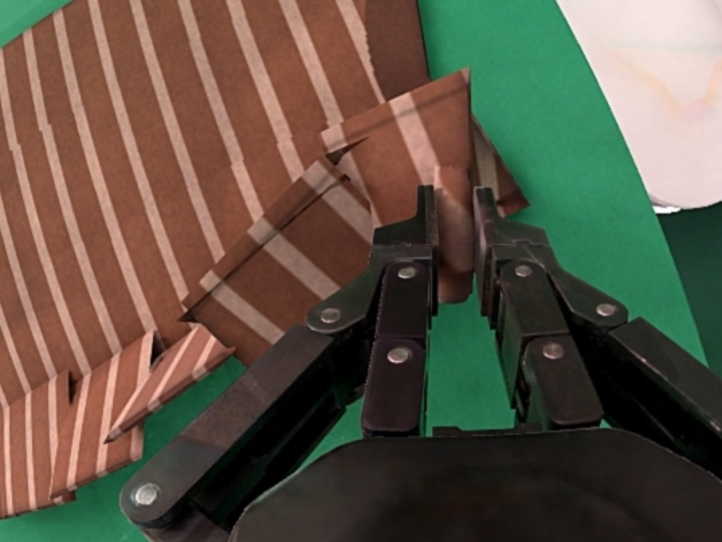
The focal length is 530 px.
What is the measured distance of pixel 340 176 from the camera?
0.570 ft

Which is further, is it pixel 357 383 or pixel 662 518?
pixel 357 383

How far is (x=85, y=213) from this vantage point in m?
0.262

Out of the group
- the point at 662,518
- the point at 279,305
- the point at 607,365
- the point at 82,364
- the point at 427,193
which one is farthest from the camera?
the point at 82,364

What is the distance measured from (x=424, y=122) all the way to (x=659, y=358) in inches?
4.23

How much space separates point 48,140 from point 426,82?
21.1 centimetres

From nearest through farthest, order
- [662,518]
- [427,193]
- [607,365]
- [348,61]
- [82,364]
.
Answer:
[662,518] < [607,365] < [427,193] < [348,61] < [82,364]

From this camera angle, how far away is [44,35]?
0.848 ft

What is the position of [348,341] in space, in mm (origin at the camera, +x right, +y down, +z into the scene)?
(-3, 15, 110)

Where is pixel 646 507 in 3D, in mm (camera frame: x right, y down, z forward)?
(39, 34, 63)

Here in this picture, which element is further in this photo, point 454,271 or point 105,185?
point 105,185

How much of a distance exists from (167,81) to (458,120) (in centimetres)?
16.6

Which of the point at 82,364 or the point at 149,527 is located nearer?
the point at 149,527

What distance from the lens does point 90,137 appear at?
10.19 inches

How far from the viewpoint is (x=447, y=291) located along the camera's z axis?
16.3 cm

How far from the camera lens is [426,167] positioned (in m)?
0.168

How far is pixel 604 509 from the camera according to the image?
61 millimetres

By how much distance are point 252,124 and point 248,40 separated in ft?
0.142

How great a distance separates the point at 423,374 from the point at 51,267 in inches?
10.04

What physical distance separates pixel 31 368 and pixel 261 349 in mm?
183

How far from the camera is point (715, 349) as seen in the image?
0.867m

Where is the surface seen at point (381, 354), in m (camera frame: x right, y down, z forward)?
(0.004, 0.016, 0.099)

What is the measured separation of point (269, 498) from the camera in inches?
2.81
